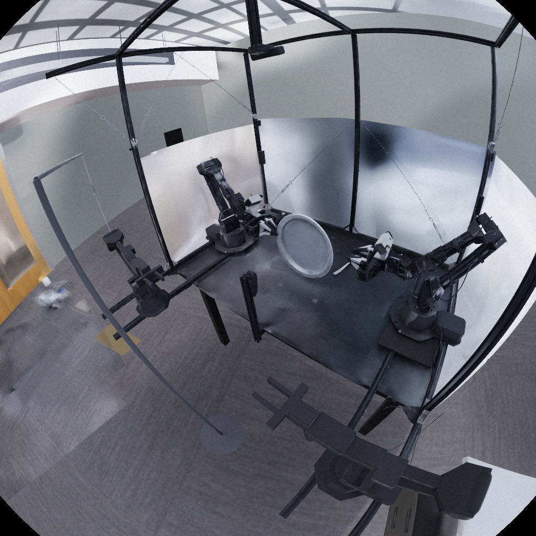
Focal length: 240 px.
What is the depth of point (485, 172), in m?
0.62
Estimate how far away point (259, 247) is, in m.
1.24
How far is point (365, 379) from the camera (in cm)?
63.7
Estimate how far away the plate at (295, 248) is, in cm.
89.8
